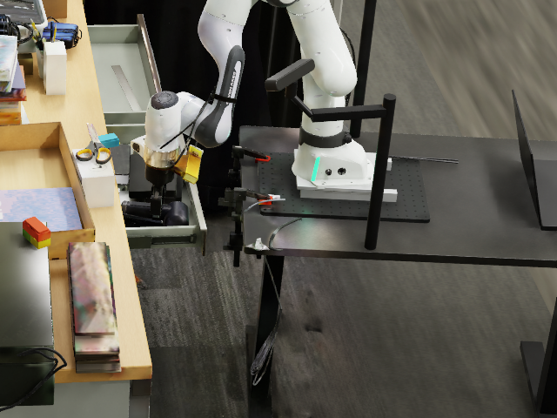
| distance from the spot at pixel column 183, row 351 to the white upright box seen at column 56, row 67 | 1.1 meters |
| the white upright box seen at column 56, row 67 camera depth | 5.0 meters |
| depth order the spot at pixel column 63, row 366 vs the spot at pixel column 183, row 351 - farther | the spot at pixel column 183, row 351 |
| lens-to-spot at pixel column 95, row 242 distance | 4.3 meters |
| depth of the spot at pixel column 231, row 355 | 5.7 meters |
